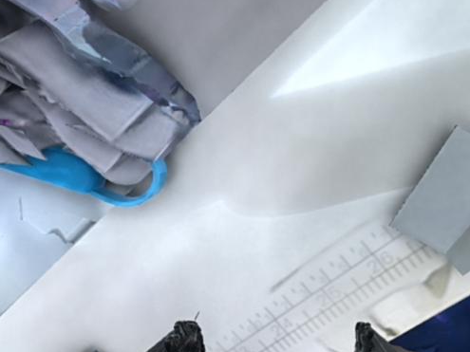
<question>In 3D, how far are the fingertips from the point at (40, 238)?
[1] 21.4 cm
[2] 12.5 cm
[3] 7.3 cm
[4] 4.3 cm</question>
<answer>2</answer>
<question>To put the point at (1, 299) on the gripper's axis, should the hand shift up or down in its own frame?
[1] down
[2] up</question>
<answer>1</answer>
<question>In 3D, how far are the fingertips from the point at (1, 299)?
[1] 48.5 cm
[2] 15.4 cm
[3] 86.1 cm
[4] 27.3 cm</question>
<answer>2</answer>
